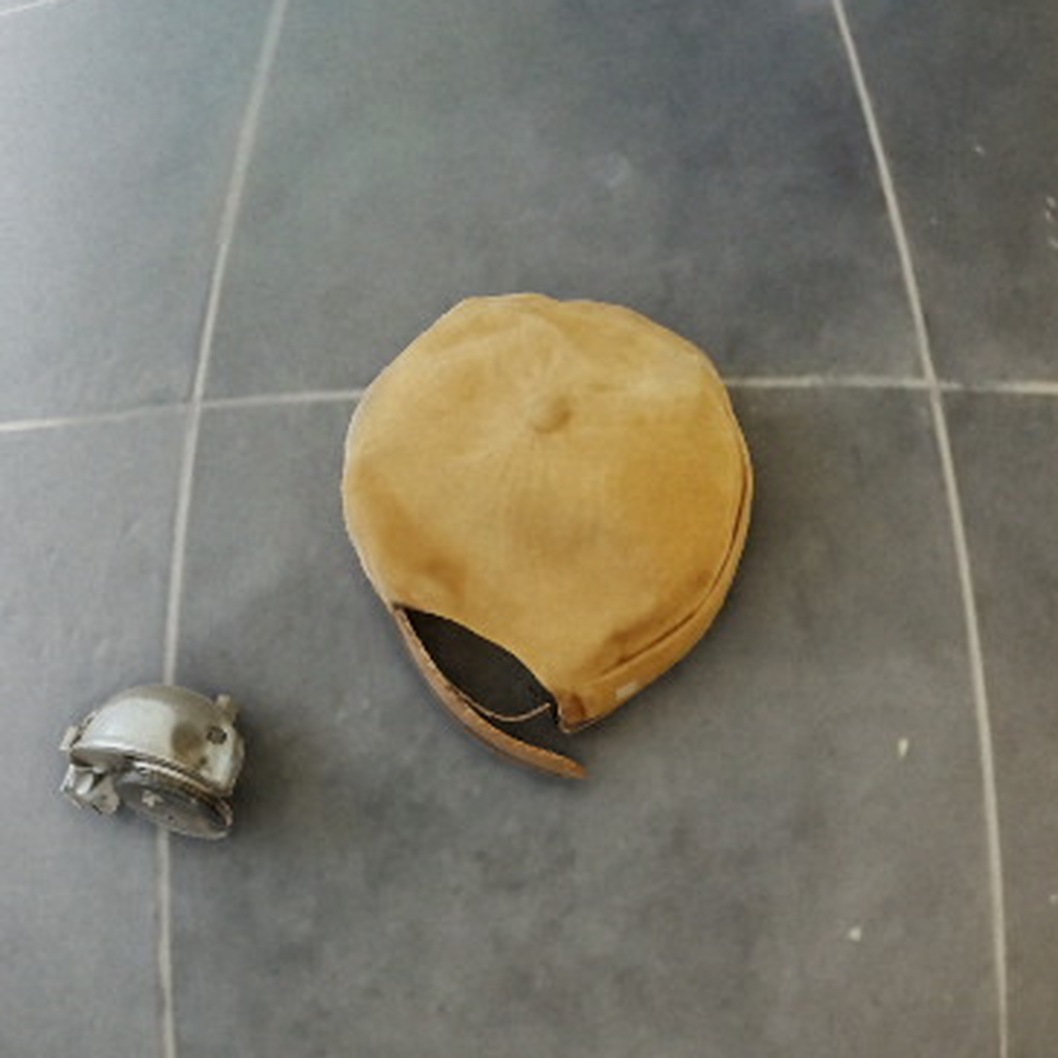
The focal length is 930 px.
<question>I'm about to grab the mustard-yellow cap at pixel column 553, row 518. How wide is it (cm)? No need to be exact. Format: JSON</question>
<answer>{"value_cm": 19}</answer>
